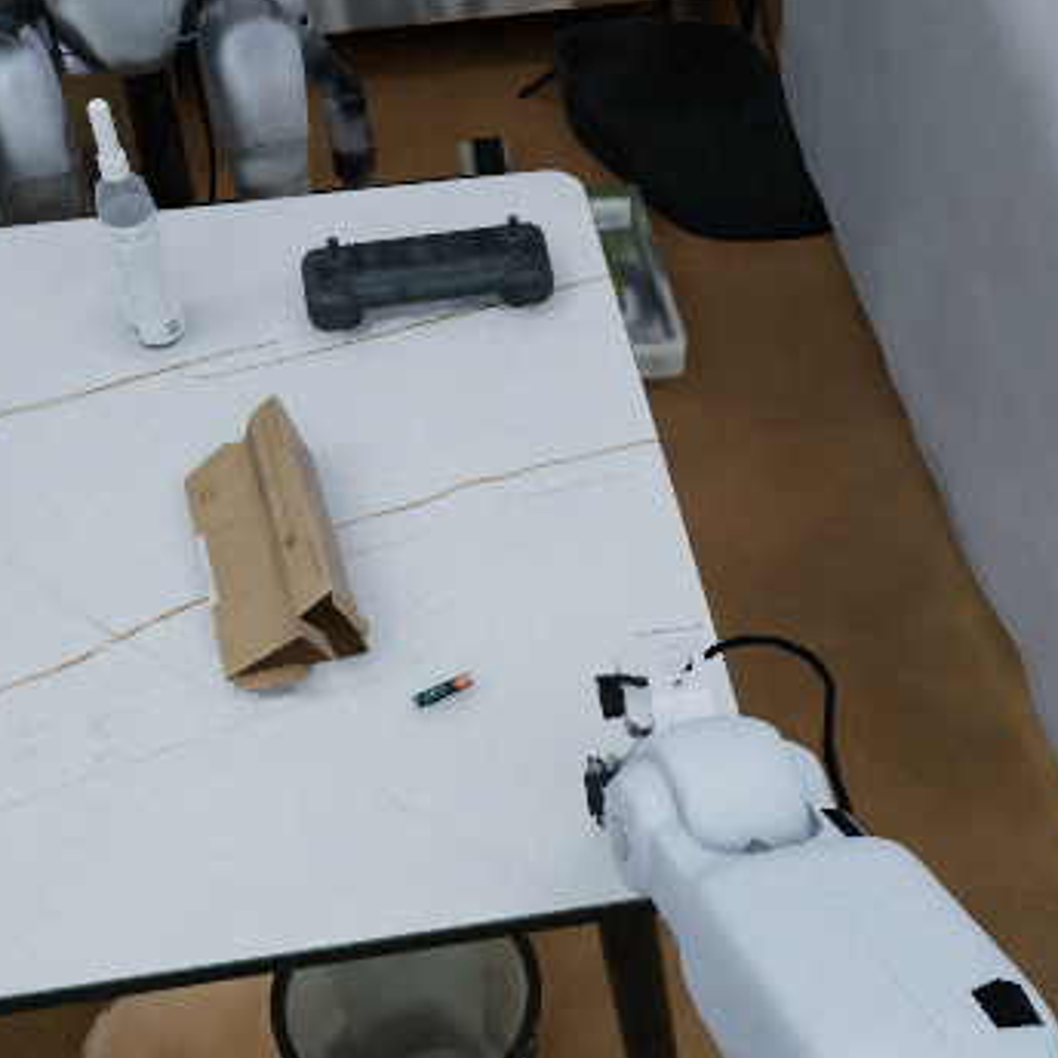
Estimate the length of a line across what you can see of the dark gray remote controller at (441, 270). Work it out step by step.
Physical span ≈ 20.9 cm
Edge pixels: (304, 288), (550, 257)
Span in the image = √((550 − 304)² + (288 − 257)²) = 248 px
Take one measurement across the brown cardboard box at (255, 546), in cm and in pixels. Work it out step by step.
Physical span ≈ 10.2 cm
Edge pixels: (199, 565), (332, 521)
Span in the image = √((332 − 199)² + (565 − 521)²) = 140 px
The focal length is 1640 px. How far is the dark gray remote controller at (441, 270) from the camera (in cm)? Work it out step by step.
Distance = focal length × physical span / span in the image = 1640 × 20.9 / 248 = 138.2 cm
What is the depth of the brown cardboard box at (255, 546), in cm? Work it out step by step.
Distance = focal length × physical span / span in the image = 1640 × 10.2 / 140 = 119.5 cm
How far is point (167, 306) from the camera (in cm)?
135.2
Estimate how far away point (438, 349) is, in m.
1.383
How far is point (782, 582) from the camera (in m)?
2.227
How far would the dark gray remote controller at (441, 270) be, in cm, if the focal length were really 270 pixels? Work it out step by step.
Distance = focal length × physical span / span in the image = 270 × 20.9 / 248 = 22.8 cm
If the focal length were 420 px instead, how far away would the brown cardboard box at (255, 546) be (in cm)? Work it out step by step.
Distance = focal length × physical span / span in the image = 420 × 10.2 / 140 = 30.6 cm
